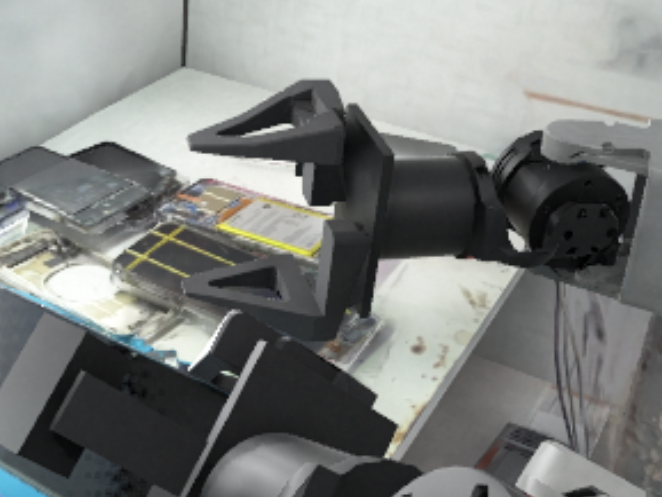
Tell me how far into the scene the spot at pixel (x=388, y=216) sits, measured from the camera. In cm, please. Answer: Roughly 55.3 cm.
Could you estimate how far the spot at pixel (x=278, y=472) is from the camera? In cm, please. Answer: Somewhere near 31.6 cm.
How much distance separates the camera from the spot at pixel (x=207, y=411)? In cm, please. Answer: The depth is 44.0 cm.
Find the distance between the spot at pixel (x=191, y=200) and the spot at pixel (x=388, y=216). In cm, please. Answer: About 32.3 cm apart.
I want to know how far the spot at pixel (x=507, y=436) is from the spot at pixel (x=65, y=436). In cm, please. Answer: About 71.0 cm apart.
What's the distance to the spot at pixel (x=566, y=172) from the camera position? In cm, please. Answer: 58.1 cm from the camera.
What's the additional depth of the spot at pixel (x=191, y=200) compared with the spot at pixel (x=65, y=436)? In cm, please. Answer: Approximately 53.9 cm.
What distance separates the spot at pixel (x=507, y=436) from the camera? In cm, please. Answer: Around 95.9 cm.
